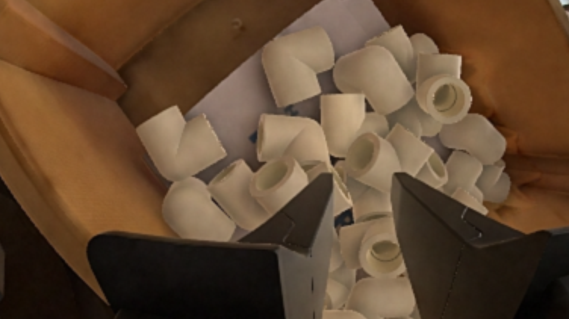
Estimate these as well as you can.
Query: Determine how far the end effector tips are from the pipe elbow at [388, 76].
(1) 29 mm (2) 62 mm (3) 133 mm (4) 13 mm
Result: (3)
Query: Do I correct left or right to get aligned with the surface at [18, 278]?
(1) right (2) left
Result: (2)
Query: Suppose you drive the end effector forward by 20 mm. Would you still come up short of the surface at [18, 278]?
(1) Yes (2) No
Result: (1)
Query: How much space is there between your fingertips and the surface at [404, 281]?
(1) 170 mm (2) 310 mm
Result: (1)
Query: What is the vertical displacement of the surface at [18, 278] from the gripper axis in the gripper's own frame?
(1) up 140 mm (2) down 140 mm
Result: (2)
